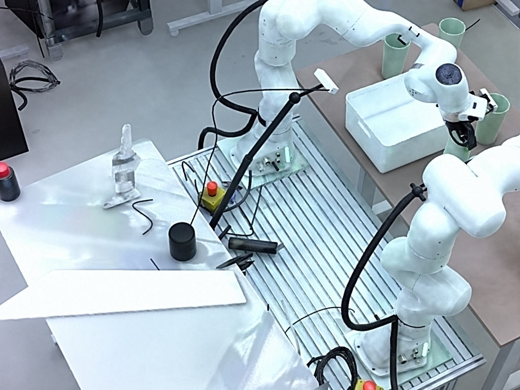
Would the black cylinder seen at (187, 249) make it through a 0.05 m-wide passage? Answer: No.
